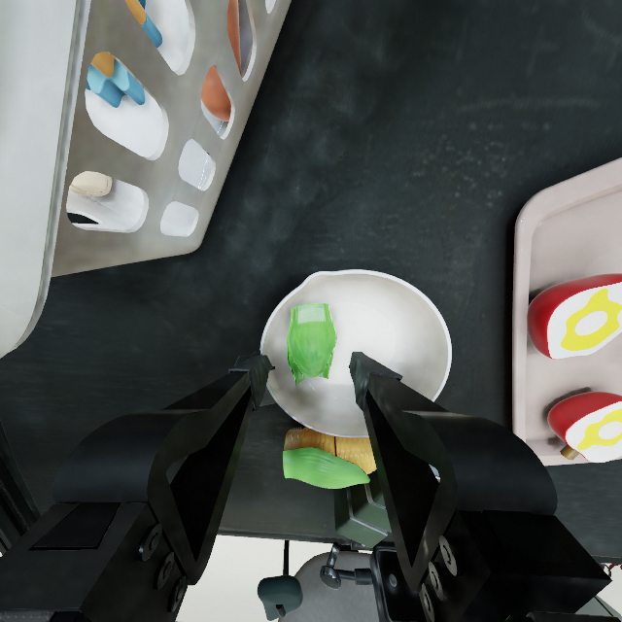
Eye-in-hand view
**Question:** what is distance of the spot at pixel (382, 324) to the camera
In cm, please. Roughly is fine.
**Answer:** Depth: 13 centimeters.

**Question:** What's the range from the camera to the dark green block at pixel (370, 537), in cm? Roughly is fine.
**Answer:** Estimated at 15 centimeters.

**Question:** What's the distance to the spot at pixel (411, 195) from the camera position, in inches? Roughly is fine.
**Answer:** About 5 inches from the camera.

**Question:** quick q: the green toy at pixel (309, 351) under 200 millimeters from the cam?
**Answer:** yes

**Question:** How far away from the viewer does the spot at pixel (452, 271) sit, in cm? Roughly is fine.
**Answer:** Close to 13 centimeters.

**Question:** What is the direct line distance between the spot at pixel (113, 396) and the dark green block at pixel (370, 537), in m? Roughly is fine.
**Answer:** Around 0.25 meters, point to point.

